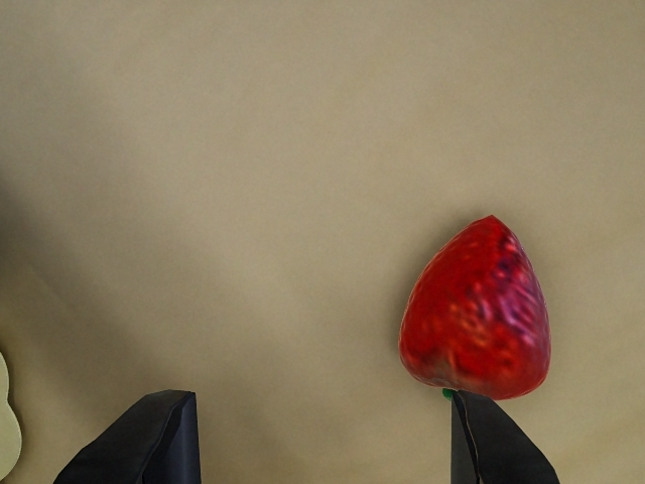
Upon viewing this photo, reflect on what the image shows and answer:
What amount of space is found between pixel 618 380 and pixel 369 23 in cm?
13.0

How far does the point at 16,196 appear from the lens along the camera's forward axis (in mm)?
223

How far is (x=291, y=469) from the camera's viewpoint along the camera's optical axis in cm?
24.6

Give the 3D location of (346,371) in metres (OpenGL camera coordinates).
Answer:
(0.007, -0.039, -0.237)

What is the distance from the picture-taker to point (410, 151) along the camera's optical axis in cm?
21.8

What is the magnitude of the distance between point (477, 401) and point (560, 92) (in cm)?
9.8

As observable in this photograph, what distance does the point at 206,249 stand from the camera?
0.226 m

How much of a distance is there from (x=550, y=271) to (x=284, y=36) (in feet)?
0.331

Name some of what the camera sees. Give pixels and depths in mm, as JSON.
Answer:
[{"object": "red strawberry", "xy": [504, 354], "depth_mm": 192}]

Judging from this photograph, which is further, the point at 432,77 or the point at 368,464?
the point at 368,464

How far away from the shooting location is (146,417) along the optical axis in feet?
0.491

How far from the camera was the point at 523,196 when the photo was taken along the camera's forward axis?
221 millimetres

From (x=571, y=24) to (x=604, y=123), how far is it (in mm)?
29

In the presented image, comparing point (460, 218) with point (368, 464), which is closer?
point (460, 218)

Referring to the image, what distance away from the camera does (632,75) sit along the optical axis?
0.212 m

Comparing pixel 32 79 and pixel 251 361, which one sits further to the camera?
pixel 251 361

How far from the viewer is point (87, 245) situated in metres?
0.226

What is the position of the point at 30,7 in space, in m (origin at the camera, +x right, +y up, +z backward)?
(-0.077, 0.062, -0.209)
